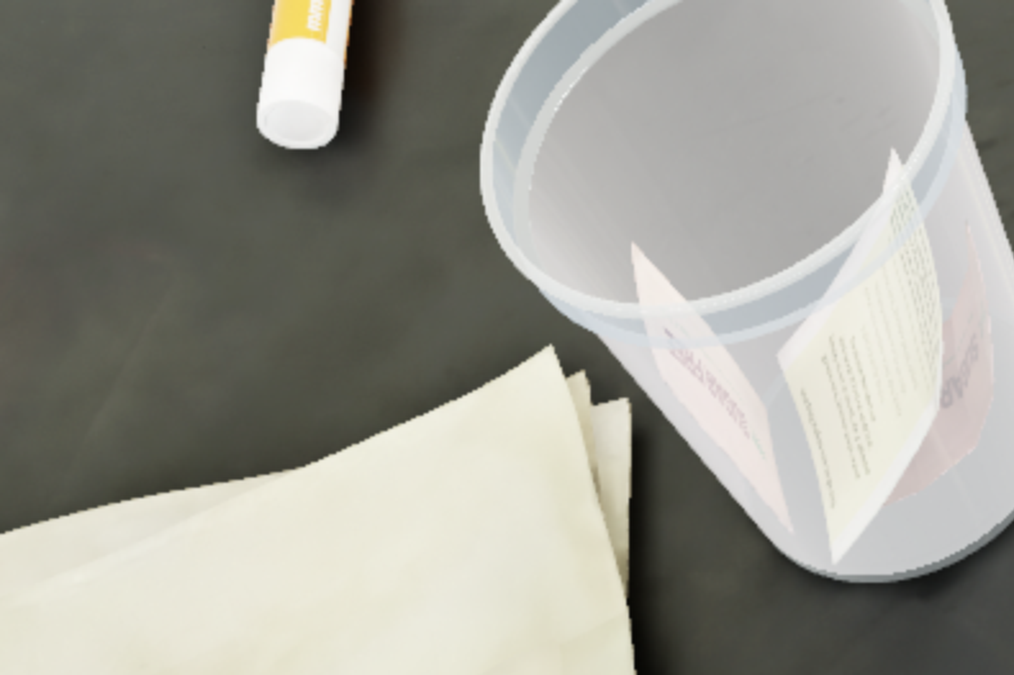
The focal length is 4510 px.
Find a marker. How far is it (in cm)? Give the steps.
Location: (291, 119)
Endpoints: (264, 67), (343, 77)
Size in pixels = √((343 - 264)² + (77 - 67)²) = 80 px
Real size ≈ 1.8 cm
Depth = focal length · real size / size in pixels = 4510 · 1.8 / 80 = 101.5 cm
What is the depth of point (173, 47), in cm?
104.8
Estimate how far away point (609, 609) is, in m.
0.904
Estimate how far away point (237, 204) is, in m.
1.014
